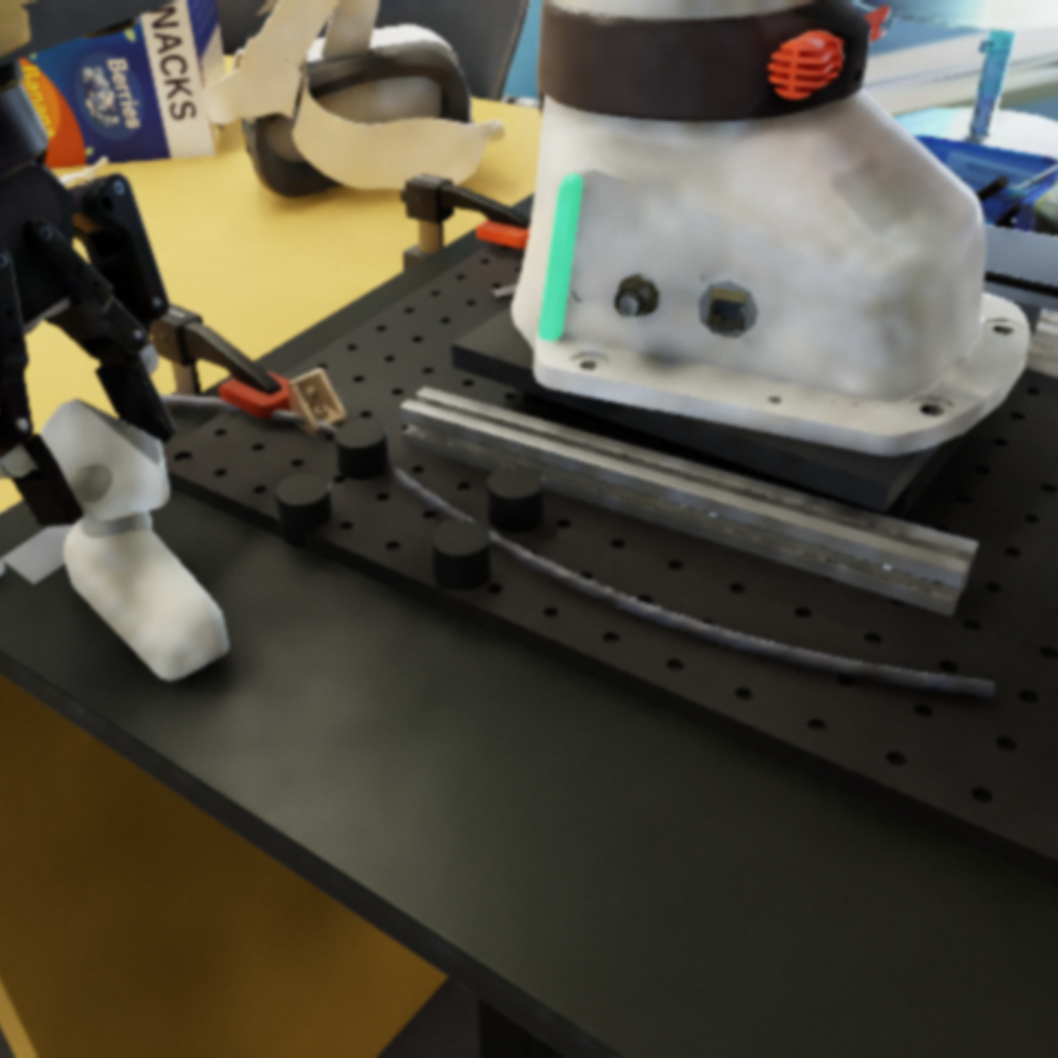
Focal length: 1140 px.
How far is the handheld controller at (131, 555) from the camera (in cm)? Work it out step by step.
True span ≈ 11.9 cm
Endpoints: (75, 399), (175, 678)
Span in pixels = sqrt((175 - 75)^2 + (678 - 399)^2) = 296 px
Distance from the camera = focal length * true span / span in pixels = 1140 * 11.9 / 296 = 45.8 cm
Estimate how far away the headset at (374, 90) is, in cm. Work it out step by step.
True span ≈ 20.4 cm
Endpoints: (205, 105), (467, 83)
Span in pixels = sqrt((467 - 205)^2 + (105 - 83)^2) = 263 px
Distance from the camera = focal length * true span / span in pixels = 1140 * 20.4 / 263 = 88.4 cm
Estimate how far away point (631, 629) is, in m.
0.419
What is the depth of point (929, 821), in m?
0.349
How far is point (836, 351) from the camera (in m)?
0.436
